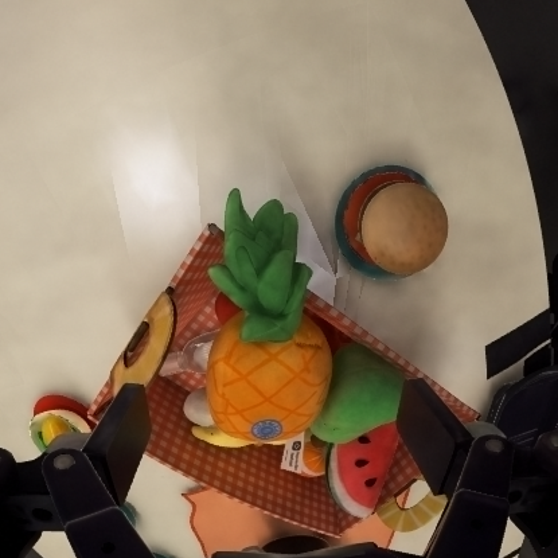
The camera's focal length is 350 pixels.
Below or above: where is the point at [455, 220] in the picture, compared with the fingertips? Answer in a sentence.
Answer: The point at [455, 220] appears above the fingertips in the picture.
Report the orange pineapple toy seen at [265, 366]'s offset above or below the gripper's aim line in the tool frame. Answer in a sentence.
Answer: Move the gripper 2.7 centimeters down.
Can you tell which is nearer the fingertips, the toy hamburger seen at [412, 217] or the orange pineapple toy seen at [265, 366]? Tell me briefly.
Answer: Nearer: the orange pineapple toy
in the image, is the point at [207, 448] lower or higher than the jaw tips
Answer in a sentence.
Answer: In the image, the point at [207, 448] appears lower than the jaw tips.
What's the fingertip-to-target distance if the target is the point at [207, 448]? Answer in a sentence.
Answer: It measures 19.9 centimeters.
